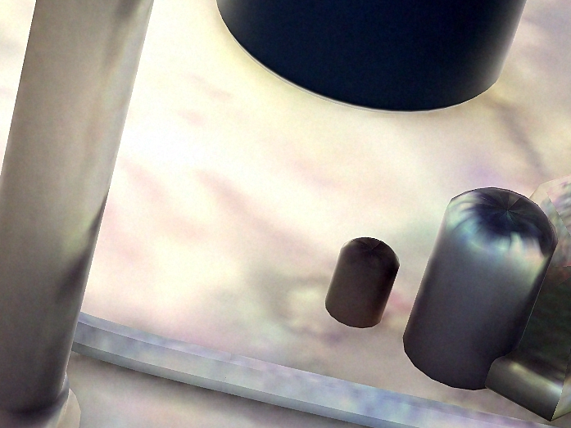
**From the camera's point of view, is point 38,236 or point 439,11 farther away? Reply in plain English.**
Point 439,11 is the farther one.

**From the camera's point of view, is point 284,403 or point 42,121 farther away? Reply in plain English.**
Point 284,403 is the farther one.

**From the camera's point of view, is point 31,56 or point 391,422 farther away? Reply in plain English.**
Point 391,422 is the farther one.

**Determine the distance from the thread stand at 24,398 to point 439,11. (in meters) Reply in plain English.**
They're about 0.142 m apart.

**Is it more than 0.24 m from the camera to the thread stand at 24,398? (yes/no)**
Yes.

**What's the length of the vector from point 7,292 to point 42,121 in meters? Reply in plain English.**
Around 0.034 m, point to point.

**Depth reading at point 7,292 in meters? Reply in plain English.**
Roughly 0.382 m from the viewpoint.

